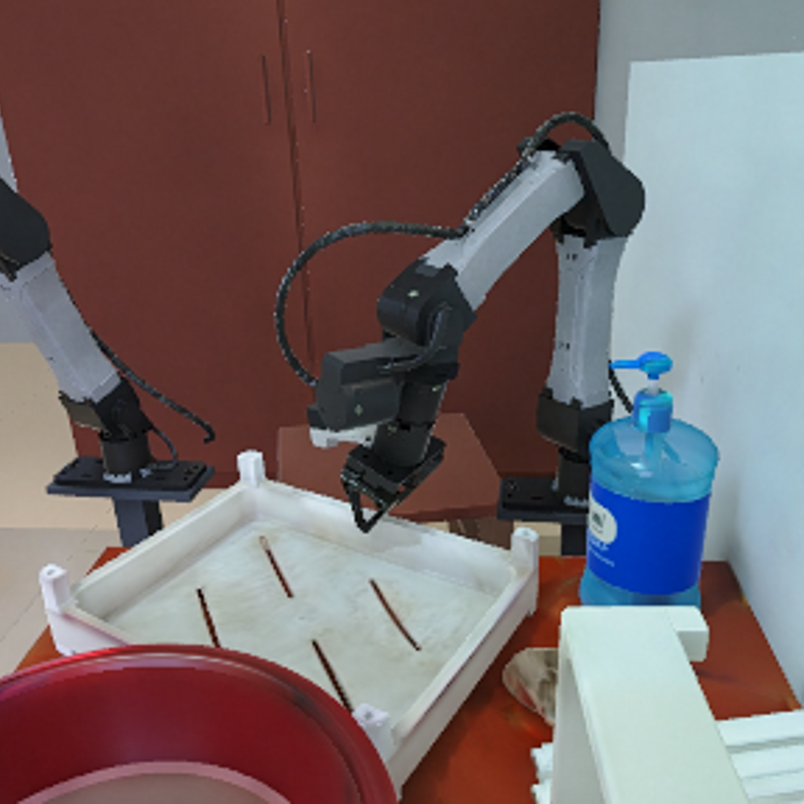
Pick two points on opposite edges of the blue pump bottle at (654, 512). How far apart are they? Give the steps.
Actual span ≈ 10.9 cm
Edge pixels: (589, 509), (708, 516)
Span in pixels = √((708 − 589)² + (516 − 509)²) = 119 px
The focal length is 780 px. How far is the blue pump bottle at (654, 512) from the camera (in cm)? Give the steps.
Depth = focal length × actual span / span in pixels = 780 × 10.9 / 119 = 71.4 cm
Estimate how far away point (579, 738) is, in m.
0.365
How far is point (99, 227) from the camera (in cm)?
178.1
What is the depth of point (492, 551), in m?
0.800
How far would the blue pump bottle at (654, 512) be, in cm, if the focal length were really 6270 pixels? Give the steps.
Depth = focal length × actual span / span in pixels = 6270 × 10.9 / 119 = 574.3 cm
